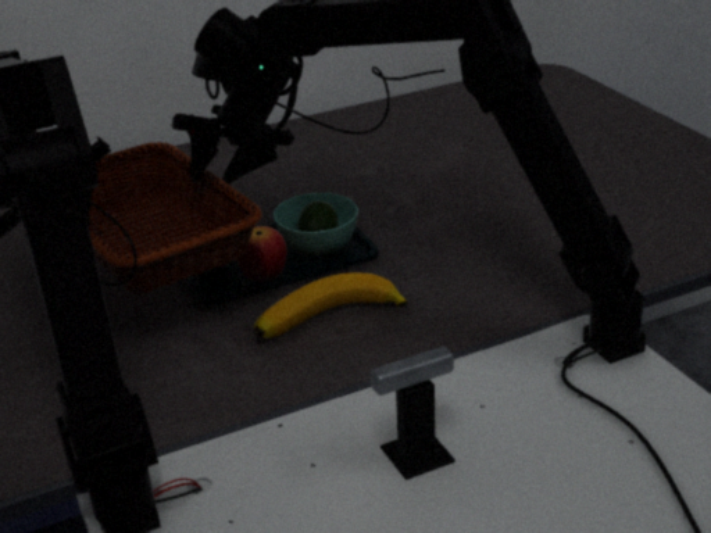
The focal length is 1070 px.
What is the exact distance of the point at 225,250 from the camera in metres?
1.28

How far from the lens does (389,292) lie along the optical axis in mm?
1386

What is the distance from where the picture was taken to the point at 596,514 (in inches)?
41.52

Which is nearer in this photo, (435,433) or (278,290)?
(435,433)

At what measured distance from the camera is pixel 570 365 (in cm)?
127.6

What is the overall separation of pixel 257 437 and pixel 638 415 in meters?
0.42

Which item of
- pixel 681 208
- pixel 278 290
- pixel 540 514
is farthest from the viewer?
pixel 681 208

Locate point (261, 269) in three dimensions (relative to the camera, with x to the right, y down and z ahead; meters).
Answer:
(-0.125, 0.005, 1.425)

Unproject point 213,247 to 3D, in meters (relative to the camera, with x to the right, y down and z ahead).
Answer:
(-0.168, -0.022, 1.262)

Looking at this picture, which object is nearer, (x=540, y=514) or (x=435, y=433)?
(x=540, y=514)

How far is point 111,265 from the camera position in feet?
4.06

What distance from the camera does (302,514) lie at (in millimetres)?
1075

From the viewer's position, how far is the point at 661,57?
2.31 m

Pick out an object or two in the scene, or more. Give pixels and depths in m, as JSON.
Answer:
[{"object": "yellow banana", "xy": [345, 289], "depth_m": 1.379}]

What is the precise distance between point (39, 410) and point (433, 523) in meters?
0.49

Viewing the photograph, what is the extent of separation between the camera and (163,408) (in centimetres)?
123.4

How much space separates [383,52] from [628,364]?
3.084 feet

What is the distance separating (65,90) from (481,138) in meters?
1.04
